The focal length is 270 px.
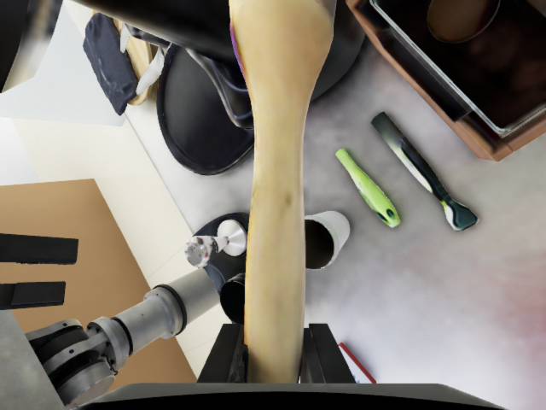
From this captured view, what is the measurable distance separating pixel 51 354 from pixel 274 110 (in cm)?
68.9

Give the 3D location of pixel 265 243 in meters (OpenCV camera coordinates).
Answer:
(-0.002, 0.010, 0.074)

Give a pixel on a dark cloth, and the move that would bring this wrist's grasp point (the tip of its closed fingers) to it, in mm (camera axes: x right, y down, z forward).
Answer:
[115,89], offset (-282, -262, 390)

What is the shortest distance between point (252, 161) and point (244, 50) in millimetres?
327

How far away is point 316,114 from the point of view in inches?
13.09

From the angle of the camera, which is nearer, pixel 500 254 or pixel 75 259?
pixel 500 254

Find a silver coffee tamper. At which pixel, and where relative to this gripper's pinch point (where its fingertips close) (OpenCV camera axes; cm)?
(200, 255), offset (-9.4, 1.0, 25.8)

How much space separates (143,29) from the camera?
0.613ft

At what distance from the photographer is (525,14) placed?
0.183m

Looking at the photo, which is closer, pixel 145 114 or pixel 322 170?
pixel 322 170

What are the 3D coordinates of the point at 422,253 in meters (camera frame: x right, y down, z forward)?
(0.164, 0.053, 0.297)

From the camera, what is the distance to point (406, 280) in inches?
12.21

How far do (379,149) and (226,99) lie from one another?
19.6 centimetres

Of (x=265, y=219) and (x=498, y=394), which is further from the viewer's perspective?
(x=498, y=394)

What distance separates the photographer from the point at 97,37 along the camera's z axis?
1.625 feet

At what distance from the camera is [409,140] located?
28.5 centimetres

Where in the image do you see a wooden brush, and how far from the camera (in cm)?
(274, 336), 7.6 cm

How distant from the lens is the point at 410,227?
29.9 cm

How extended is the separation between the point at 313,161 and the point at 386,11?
165 millimetres

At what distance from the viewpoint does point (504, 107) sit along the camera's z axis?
205mm
